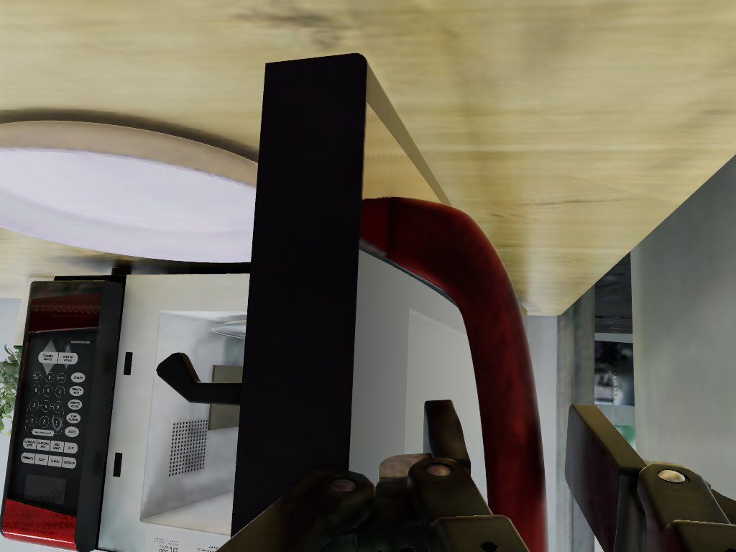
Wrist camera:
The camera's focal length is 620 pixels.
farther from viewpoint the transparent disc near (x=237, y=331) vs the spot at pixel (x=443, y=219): the transparent disc near (x=237, y=331)
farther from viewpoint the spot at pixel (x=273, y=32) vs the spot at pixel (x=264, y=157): the spot at pixel (x=273, y=32)
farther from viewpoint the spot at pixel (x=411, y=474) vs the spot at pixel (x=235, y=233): the spot at pixel (x=235, y=233)
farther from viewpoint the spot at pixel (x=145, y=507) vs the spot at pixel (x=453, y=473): the spot at pixel (x=145, y=507)
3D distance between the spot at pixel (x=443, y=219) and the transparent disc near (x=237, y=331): 62.0 centimeters
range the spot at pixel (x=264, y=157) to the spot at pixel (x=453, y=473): 8.8 centimeters
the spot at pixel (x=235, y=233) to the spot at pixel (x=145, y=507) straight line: 30.1 centimeters
